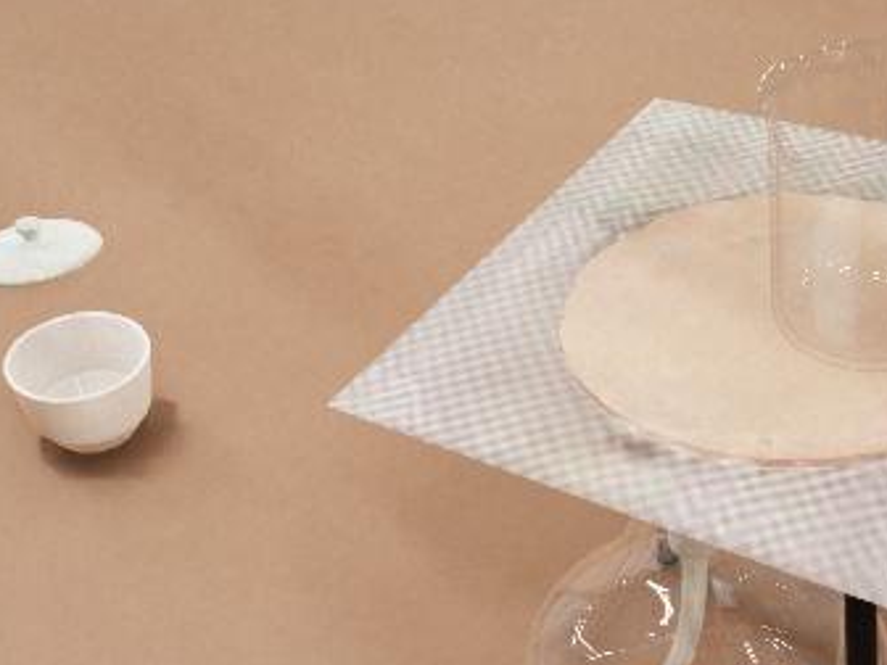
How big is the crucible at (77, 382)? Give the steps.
Real size ≈ 4.1 cm
Edge pixels: (8, 382), (150, 382)
Apparent size = 150 - 8 = 142 px
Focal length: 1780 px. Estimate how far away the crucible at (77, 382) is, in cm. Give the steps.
Depth = focal length * real size / apparent size = 1780 * 4.1 / 142 = 51.4 cm
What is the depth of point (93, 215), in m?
0.638
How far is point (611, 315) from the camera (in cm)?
33.8
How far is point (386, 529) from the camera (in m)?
0.476
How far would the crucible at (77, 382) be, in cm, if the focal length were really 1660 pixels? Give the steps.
Depth = focal length * real size / apparent size = 1660 * 4.1 / 142 = 47.9 cm
